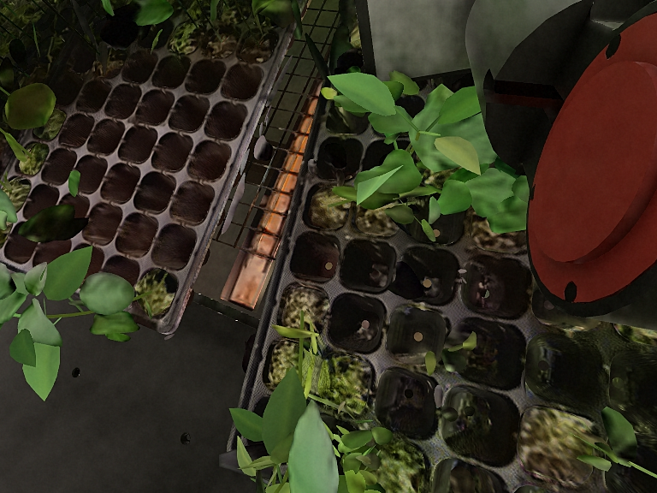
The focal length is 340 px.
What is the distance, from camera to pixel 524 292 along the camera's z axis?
0.22 meters

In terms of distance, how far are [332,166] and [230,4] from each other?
0.699ft

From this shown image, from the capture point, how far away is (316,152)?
296 mm

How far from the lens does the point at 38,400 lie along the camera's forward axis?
17.89 inches

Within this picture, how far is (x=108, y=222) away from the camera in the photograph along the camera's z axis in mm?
350

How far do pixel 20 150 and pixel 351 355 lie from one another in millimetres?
398

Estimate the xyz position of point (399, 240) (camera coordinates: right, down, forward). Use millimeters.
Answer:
(53, -5, 254)

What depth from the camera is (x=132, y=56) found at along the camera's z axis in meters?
0.38

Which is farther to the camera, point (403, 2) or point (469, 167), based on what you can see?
point (403, 2)

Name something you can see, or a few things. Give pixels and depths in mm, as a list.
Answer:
- lanky seedling (499, 189): 166 mm
- small seedling (109, 292): 197 mm

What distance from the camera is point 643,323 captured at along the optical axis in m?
0.05

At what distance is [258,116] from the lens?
12.64 inches

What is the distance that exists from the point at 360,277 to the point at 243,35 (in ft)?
0.89

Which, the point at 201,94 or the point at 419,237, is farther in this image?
the point at 201,94

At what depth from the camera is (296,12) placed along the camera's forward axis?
33.5cm

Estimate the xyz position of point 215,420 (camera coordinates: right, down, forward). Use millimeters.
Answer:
(-131, 202, 397)

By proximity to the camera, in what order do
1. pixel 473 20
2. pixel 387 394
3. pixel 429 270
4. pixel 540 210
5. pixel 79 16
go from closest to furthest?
pixel 540 210, pixel 473 20, pixel 387 394, pixel 429 270, pixel 79 16

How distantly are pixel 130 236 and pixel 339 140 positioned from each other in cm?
22.0
